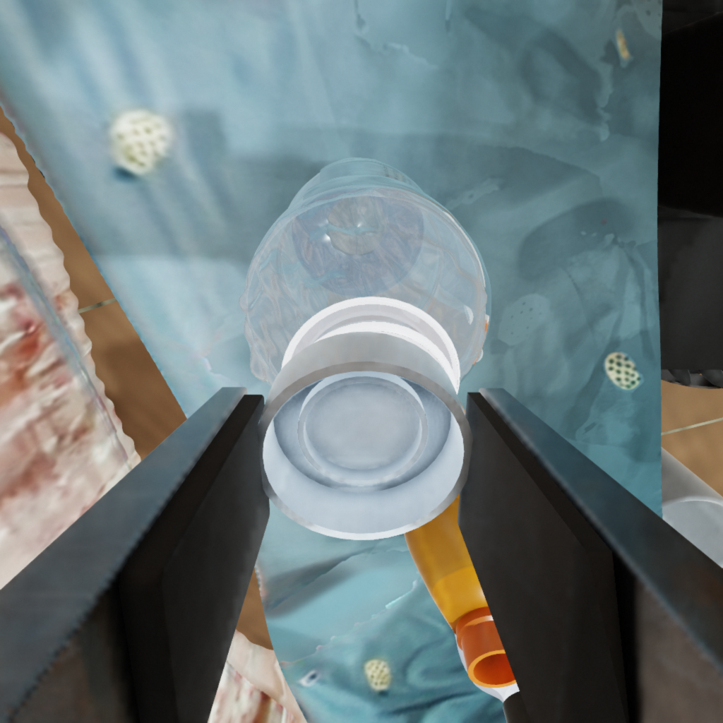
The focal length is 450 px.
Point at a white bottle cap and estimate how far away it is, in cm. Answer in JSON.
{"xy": [358, 433], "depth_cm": 7.9}
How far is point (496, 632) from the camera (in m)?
0.164
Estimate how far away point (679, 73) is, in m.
0.361
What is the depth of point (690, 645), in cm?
2.8
